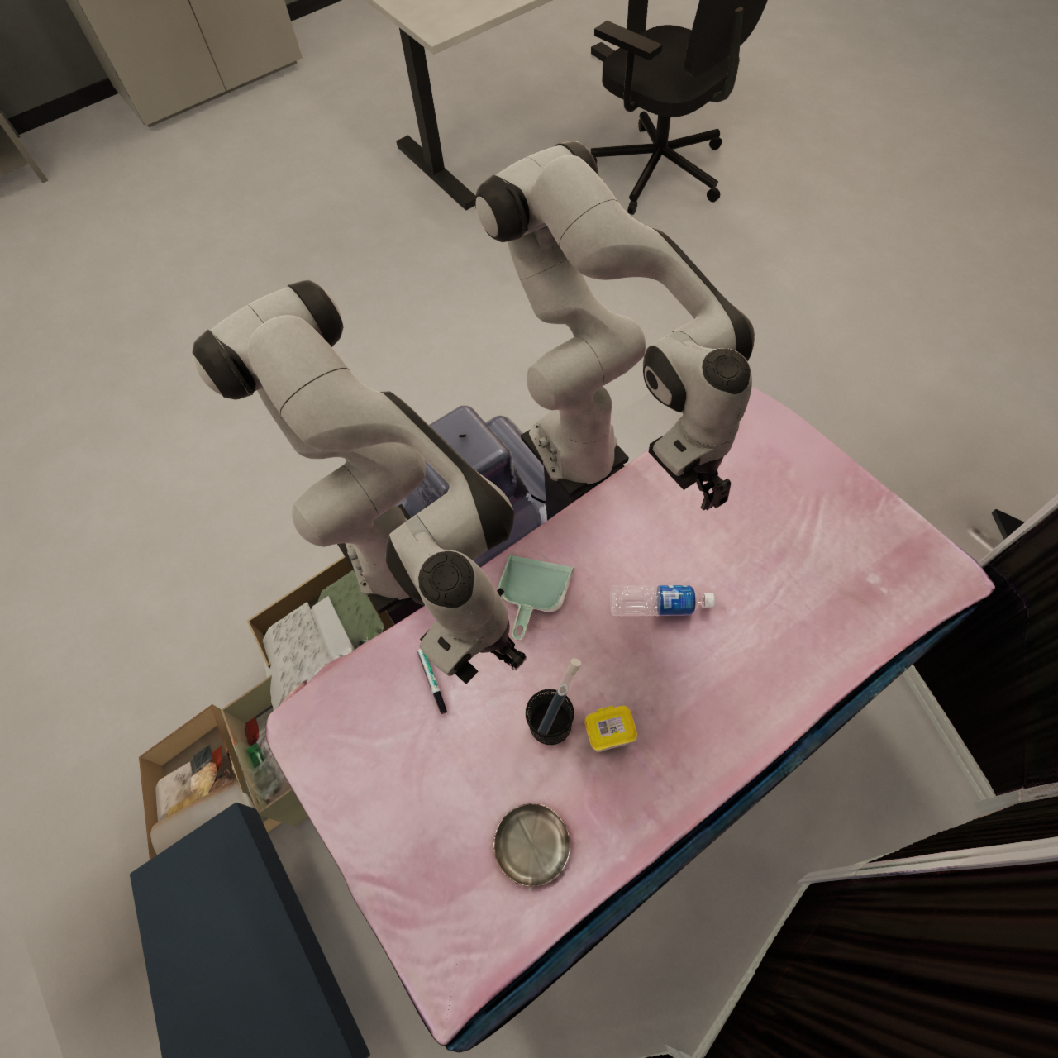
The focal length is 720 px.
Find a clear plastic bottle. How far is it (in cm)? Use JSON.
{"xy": [668, 605], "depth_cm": 146.0}
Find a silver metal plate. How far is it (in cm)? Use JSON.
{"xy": [520, 848], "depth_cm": 130.9}
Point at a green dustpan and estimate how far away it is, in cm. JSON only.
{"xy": [536, 586], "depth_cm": 155.3}
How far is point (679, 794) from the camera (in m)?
1.335
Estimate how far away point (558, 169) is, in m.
1.080
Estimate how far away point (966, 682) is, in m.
1.852
